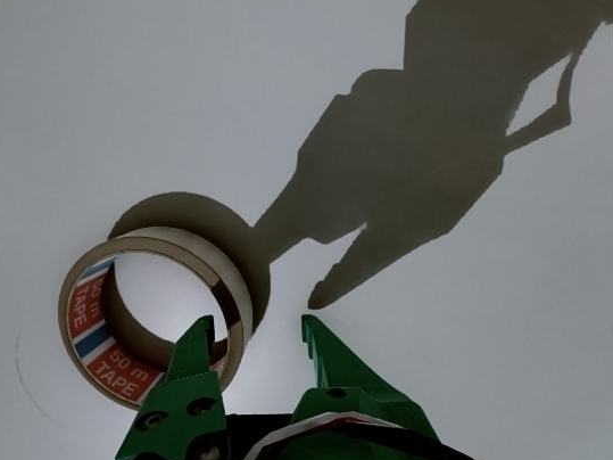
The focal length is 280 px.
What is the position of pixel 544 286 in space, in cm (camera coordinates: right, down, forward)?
(10.8, 2.4, 14.3)

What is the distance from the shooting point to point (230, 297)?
0.12m

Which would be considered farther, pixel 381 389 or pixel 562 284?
pixel 562 284

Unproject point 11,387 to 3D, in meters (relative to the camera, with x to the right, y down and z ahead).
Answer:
(-0.181, 0.095, 0.168)

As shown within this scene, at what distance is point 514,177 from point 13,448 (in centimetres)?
32.7

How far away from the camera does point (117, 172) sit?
0.13 meters

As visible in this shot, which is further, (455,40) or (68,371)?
(68,371)

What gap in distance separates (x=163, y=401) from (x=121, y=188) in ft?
0.36

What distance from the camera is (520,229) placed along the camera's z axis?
136 millimetres

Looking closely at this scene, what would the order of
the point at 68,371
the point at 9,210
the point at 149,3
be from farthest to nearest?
the point at 68,371, the point at 9,210, the point at 149,3

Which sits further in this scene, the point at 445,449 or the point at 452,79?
the point at 452,79

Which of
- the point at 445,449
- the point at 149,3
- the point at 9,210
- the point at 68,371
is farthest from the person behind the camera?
the point at 68,371

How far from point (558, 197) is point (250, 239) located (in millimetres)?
139

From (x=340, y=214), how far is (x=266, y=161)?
43 mm

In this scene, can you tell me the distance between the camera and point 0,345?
161 millimetres

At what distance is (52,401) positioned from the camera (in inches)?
6.67

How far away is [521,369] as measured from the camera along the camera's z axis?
15.4cm

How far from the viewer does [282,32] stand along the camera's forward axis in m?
0.12

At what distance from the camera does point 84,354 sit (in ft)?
0.45

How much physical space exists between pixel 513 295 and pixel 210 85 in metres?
0.17

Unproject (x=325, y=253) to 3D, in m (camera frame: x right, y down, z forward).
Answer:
(0.008, 0.010, 0.142)

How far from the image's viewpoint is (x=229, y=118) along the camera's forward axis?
0.13m

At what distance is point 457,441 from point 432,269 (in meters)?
0.10
